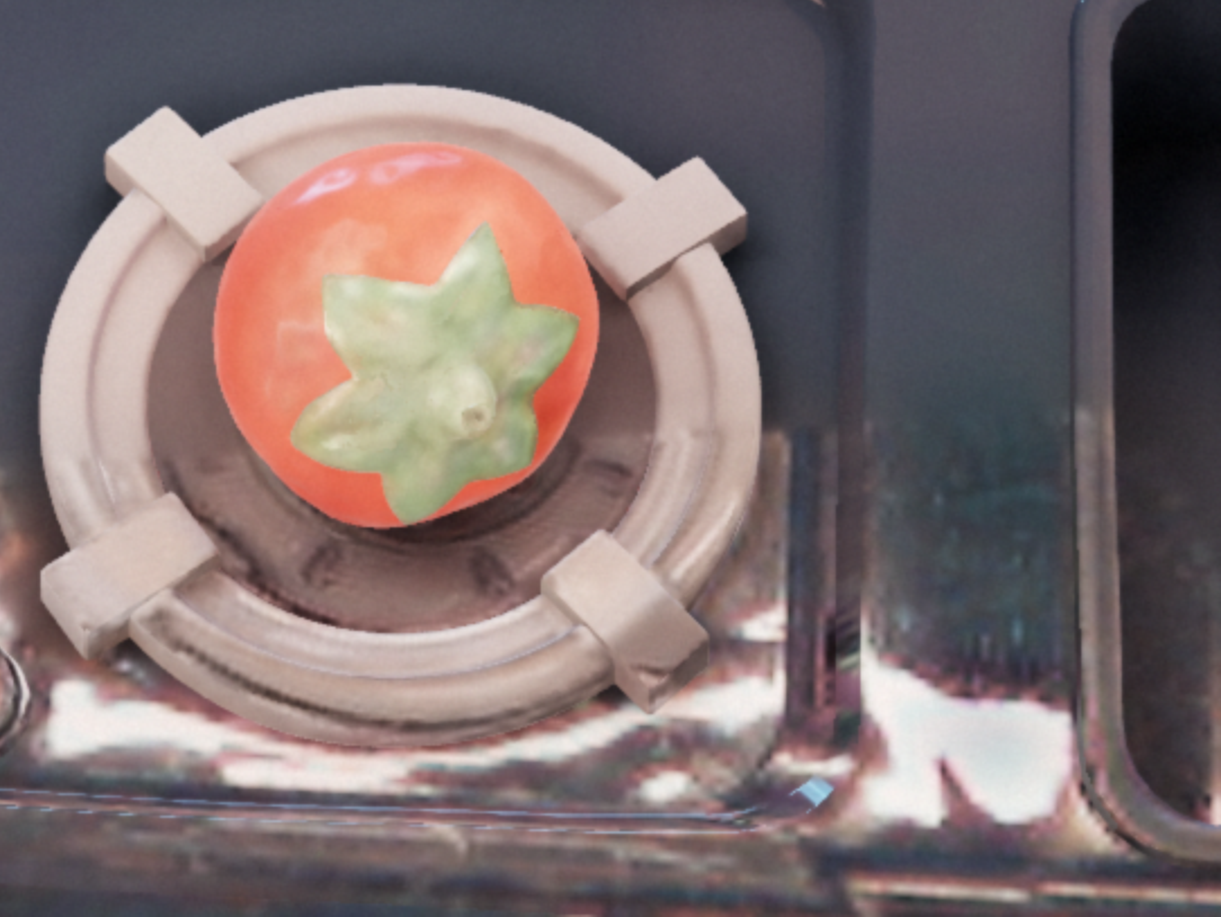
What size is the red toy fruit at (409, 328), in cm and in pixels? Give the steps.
Real size ≈ 4.1 cm
Edges: (234, 416), (576, 245)
Size in the image = √((576 - 234)² + (416 - 245)²) = 382 px
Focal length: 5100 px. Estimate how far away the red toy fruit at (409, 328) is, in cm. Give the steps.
Distance = focal length × real size / size in the image = 5100 × 4.1 / 382 = 54.7 cm
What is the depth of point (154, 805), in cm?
55.0
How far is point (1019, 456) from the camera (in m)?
0.568
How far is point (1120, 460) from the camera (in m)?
0.603
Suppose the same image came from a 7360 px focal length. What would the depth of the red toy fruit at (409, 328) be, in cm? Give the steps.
Distance = focal length × real size / size in the image = 7360 × 4.1 / 382 = 79.0 cm
